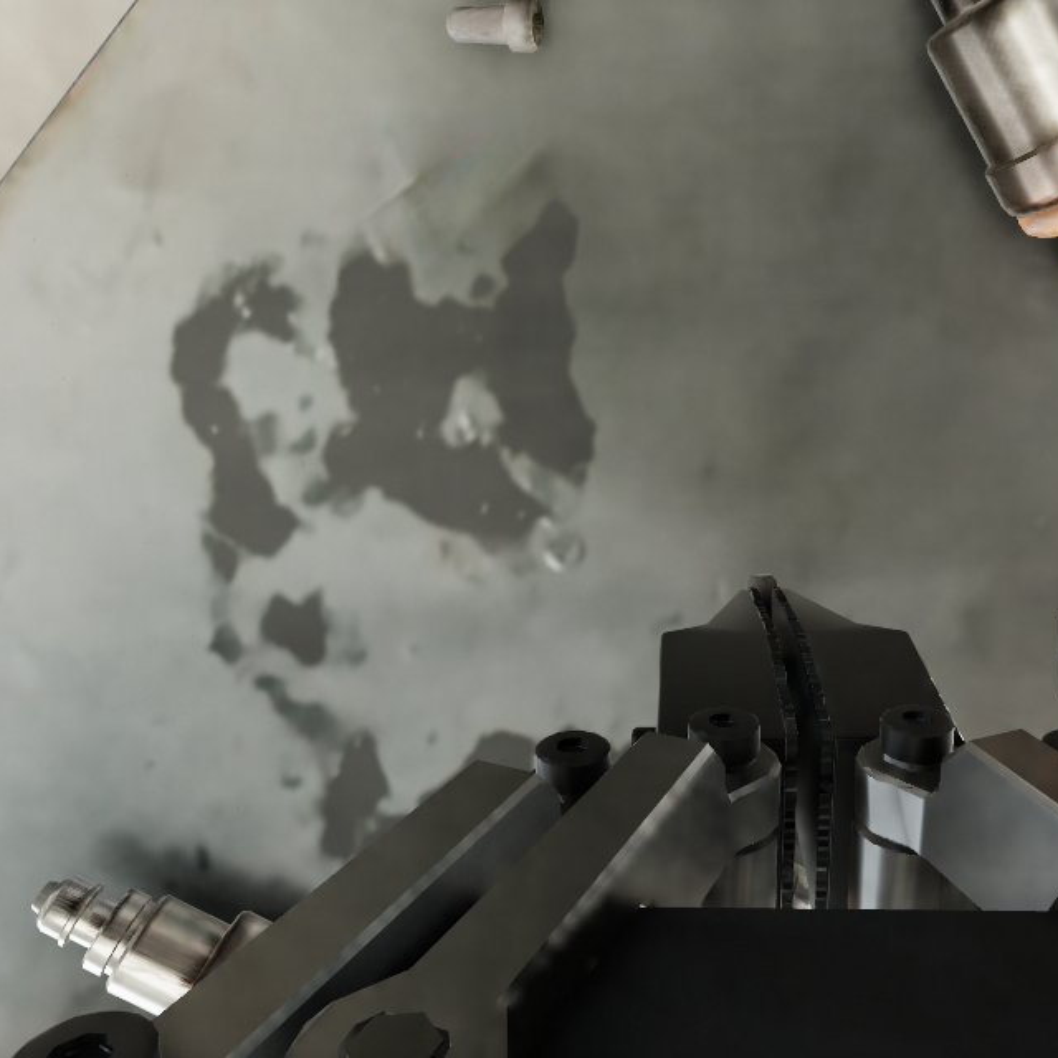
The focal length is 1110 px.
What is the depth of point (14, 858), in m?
0.191
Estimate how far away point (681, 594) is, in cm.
17.5
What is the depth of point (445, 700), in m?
0.181
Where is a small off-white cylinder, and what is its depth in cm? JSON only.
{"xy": [503, 20], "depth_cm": 14.6}
